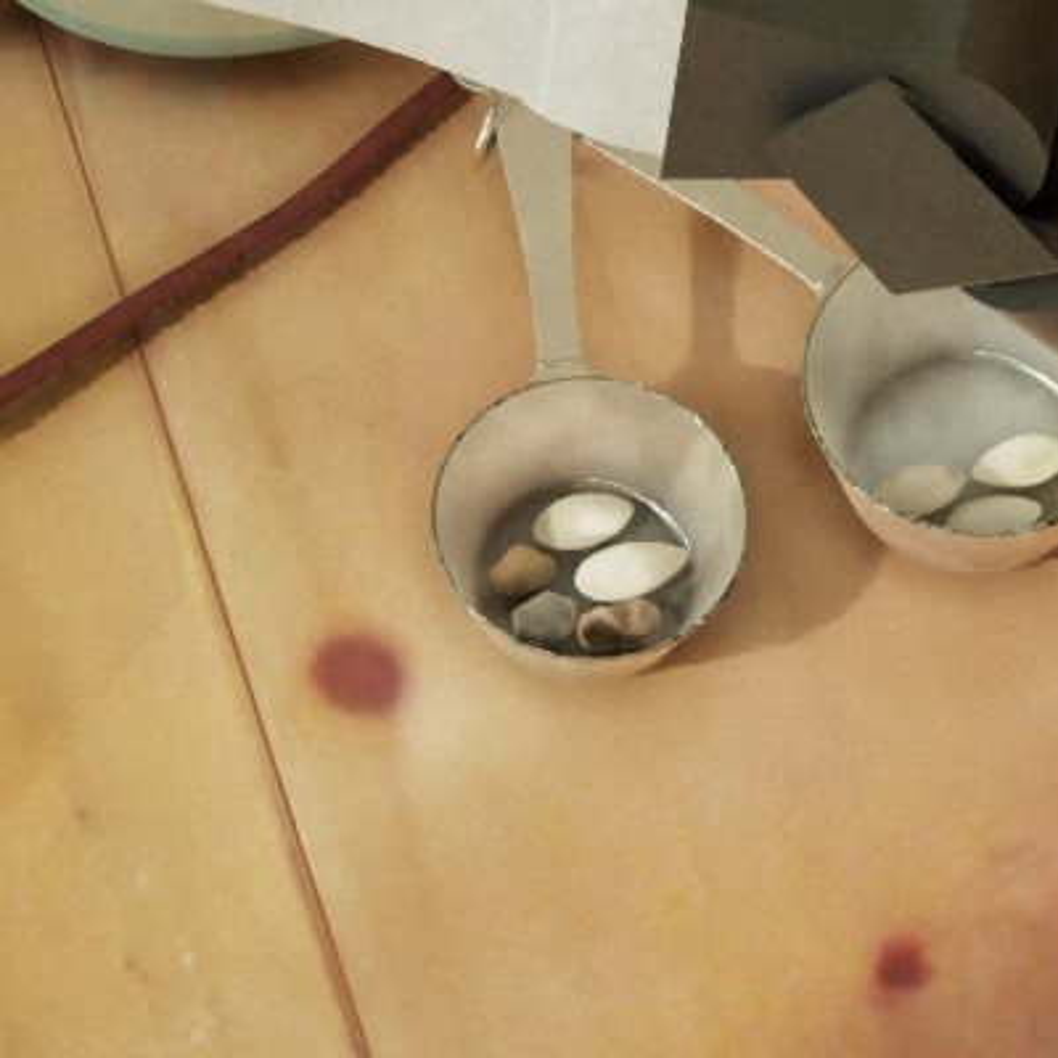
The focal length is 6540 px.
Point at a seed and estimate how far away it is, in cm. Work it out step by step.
Location: (572, 532)
Edge pixels: (534, 522), (626, 522)
Apparent size = 626 − 534 = 92 px
True size ≈ 1.8 cm
Distance from the camera = focal length × true size ÷ apparent size = 6540 × 1.8 ÷ 92 = 128.0 cm
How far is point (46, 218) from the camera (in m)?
1.327
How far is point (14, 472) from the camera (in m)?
1.300
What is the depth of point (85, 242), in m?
1.325
